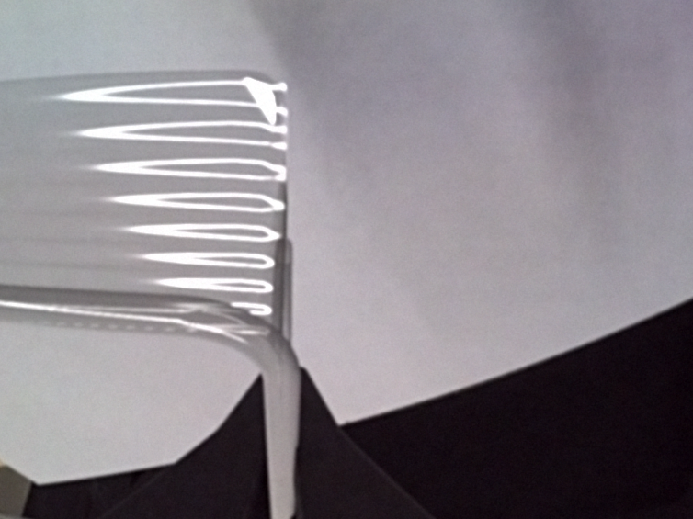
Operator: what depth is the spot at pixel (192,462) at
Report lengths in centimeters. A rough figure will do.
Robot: Estimated at 6 cm.
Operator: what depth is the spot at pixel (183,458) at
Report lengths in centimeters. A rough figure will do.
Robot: Estimated at 7 cm.
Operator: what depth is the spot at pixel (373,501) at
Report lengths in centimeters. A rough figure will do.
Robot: Estimated at 6 cm.
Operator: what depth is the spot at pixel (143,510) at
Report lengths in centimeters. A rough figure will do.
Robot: Estimated at 5 cm.
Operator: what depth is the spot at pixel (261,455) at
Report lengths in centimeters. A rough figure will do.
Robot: Estimated at 7 cm.
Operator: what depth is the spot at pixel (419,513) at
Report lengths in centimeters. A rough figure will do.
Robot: Estimated at 6 cm.
